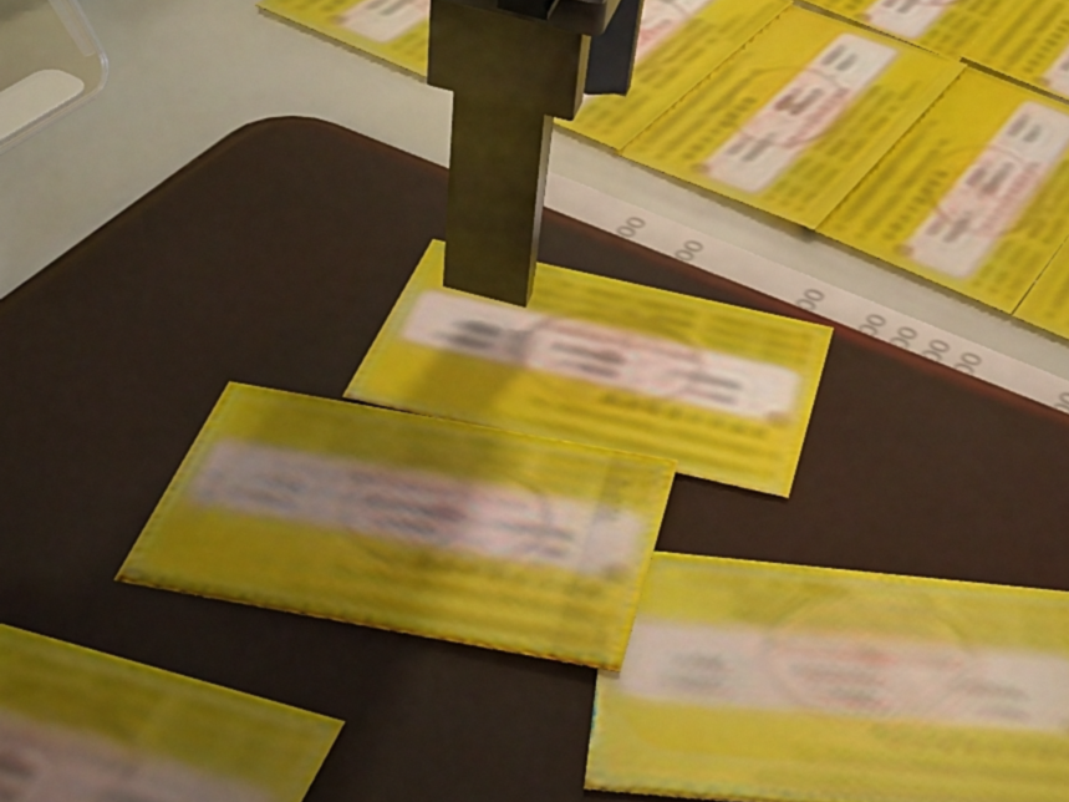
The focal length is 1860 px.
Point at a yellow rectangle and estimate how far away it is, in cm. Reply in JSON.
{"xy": [744, 421], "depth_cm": 37.8}
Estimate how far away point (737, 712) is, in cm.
32.1
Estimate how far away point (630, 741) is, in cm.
31.4
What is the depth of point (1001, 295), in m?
0.426
